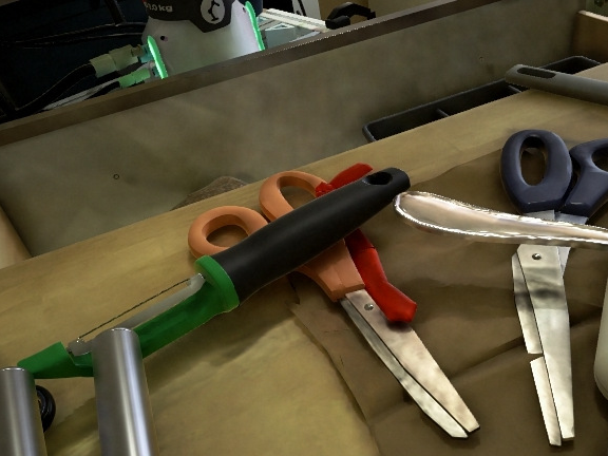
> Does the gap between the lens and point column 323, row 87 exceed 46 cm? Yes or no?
Yes
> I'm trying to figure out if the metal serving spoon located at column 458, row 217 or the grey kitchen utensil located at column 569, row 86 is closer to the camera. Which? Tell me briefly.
Closer: the metal serving spoon
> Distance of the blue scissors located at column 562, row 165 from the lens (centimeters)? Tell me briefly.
It's roughly 29.8 cm from the lens.
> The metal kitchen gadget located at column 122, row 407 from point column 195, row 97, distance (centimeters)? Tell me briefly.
Close to 49.8 cm.
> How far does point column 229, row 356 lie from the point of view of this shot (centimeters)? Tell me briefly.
I'd say 24.9 cm.
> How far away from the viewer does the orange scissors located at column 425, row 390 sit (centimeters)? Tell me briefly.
About 20.8 cm.
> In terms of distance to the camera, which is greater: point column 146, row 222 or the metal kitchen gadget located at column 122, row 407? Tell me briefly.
Point column 146, row 222 is farther.
